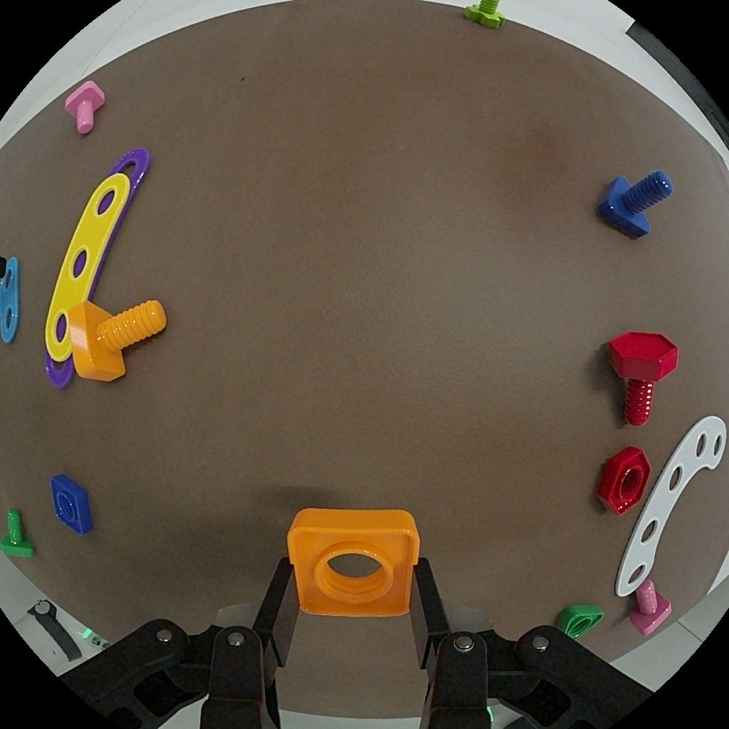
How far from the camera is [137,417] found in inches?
6.16

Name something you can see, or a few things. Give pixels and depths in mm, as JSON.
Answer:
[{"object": "yellow plate", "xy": [77, 290], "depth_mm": 148}, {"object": "blue screw", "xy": [622, 203], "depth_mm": 141}, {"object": "red hexagonal nut", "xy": [606, 492], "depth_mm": 143}, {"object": "orange screw", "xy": [87, 344], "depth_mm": 115}, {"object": "white curved plate", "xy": [665, 500], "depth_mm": 150}, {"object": "orange square nut", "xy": [321, 597], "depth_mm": 90}]

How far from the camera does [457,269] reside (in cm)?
15.6

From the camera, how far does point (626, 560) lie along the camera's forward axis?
0.491 ft

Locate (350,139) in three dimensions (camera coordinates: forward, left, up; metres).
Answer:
(0.156, 0.009, 0.144)

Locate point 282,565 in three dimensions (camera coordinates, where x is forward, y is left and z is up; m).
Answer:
(0.084, 0.028, -0.068)

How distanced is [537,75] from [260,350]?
34.4 cm

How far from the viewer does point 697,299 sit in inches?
6.10

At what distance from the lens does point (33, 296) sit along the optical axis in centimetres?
15.8

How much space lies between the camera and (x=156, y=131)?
15.8 cm

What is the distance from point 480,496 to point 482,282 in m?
0.12

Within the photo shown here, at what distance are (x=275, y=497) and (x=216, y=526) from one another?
0.05 m

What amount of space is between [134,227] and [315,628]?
315 mm

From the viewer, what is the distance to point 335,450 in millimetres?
156

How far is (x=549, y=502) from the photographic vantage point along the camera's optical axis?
0.15 m
